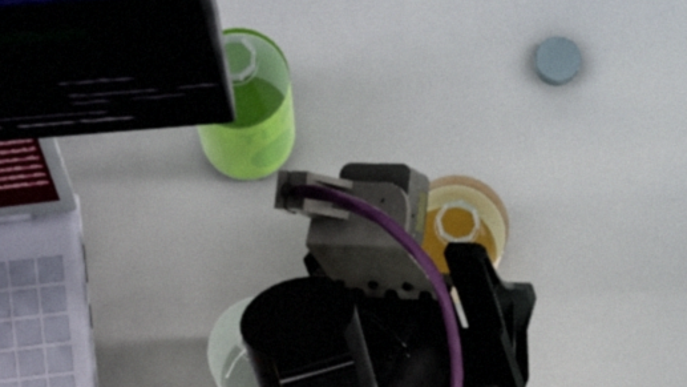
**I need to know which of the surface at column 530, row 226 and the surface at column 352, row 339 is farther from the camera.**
The surface at column 530, row 226

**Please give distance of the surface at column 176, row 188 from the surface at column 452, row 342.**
1.7 feet

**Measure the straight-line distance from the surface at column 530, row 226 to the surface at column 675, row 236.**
0.3 feet

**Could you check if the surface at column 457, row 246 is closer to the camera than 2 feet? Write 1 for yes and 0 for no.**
0

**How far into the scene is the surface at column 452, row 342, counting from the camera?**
3.3 feet

